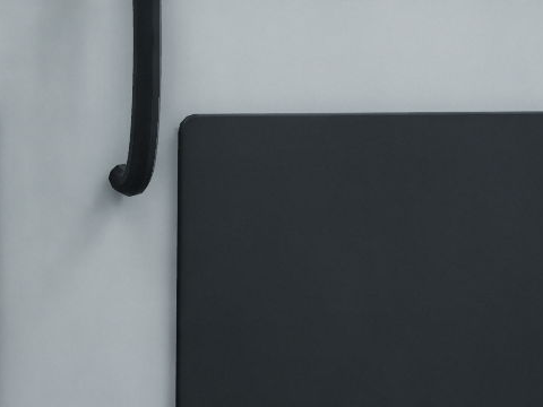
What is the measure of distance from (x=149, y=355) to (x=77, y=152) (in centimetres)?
7.2

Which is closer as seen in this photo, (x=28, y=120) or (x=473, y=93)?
(x=28, y=120)

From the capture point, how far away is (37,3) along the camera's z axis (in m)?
0.764

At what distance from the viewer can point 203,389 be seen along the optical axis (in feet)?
2.622

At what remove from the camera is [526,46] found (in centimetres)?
85.6

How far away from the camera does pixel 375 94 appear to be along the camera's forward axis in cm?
82.7

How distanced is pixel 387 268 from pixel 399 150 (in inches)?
1.59

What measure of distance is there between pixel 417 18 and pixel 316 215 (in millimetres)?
78

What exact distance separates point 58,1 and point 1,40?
0.023 meters

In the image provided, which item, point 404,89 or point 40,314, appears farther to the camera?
point 404,89

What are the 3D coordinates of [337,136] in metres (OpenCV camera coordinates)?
(0.022, -0.023, 0.818)

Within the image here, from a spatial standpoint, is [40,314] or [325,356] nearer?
[40,314]

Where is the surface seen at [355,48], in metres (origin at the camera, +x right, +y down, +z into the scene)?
(0.028, -0.052, 0.822)

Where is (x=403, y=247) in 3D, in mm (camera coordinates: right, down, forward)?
(45, 15, 833)

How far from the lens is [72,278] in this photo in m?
0.776

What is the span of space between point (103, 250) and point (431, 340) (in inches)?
5.09

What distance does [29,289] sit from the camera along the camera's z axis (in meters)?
0.769

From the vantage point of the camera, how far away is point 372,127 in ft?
2.704

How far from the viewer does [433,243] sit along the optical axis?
2.754 ft

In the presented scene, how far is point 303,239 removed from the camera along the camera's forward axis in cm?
81.4

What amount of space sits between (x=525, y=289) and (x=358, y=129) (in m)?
0.090
